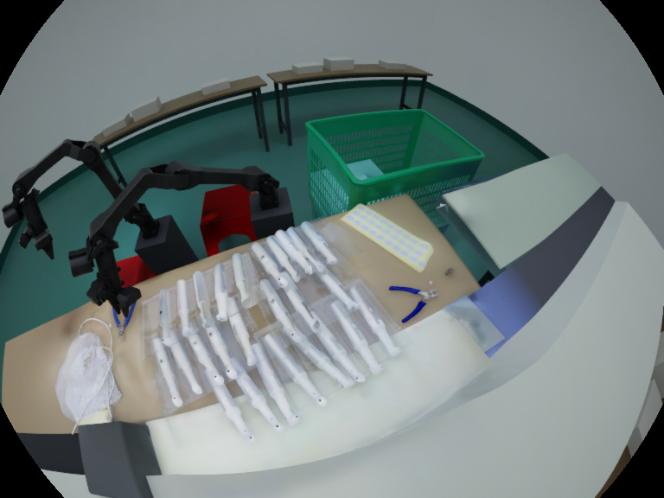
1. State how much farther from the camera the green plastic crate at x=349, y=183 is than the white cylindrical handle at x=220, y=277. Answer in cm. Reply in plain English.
The green plastic crate at x=349, y=183 is farther by 27.0cm.
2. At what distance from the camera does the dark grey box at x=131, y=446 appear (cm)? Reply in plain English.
Maybe 28.2cm.
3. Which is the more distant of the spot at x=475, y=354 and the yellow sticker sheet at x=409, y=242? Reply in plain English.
The yellow sticker sheet at x=409, y=242, I'd say.
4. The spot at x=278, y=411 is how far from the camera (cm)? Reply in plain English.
About 44.1cm from the camera.
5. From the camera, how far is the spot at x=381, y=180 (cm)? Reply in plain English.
It's 83.1cm away.
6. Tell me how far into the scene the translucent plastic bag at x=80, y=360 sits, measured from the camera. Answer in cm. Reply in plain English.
Maybe 41.5cm.
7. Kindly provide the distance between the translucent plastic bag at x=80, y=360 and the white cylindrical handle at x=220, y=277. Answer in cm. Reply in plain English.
approx 54.4cm
